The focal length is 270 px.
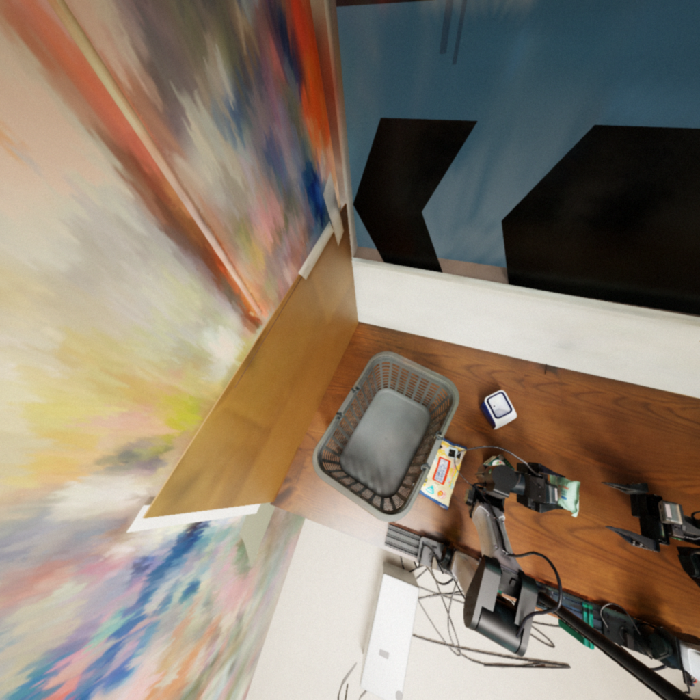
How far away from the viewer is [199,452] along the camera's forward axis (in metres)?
0.521

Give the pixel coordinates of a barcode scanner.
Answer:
(501, 404)

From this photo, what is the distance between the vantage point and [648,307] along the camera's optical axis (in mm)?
794

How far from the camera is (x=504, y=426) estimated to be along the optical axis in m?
1.022

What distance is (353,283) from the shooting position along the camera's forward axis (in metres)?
1.053

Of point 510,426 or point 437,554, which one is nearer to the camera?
point 437,554

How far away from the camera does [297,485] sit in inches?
39.55

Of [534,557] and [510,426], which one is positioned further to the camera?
[510,426]

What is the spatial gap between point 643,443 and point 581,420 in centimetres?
19.1

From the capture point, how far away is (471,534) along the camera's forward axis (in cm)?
88.4

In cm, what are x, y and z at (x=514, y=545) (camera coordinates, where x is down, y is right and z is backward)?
(61.7, 51.8, -86.0)

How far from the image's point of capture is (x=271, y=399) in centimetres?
72.4

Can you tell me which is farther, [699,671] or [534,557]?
[534,557]

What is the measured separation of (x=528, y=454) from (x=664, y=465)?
1.394ft

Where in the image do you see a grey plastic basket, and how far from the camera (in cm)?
[389,444], 100.9 cm

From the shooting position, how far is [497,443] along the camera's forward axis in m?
0.999

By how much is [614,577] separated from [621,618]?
0.309 feet

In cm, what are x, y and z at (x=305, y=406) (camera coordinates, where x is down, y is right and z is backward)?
(20.5, -16.0, -99.0)

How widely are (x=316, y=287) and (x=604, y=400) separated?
1.145 m
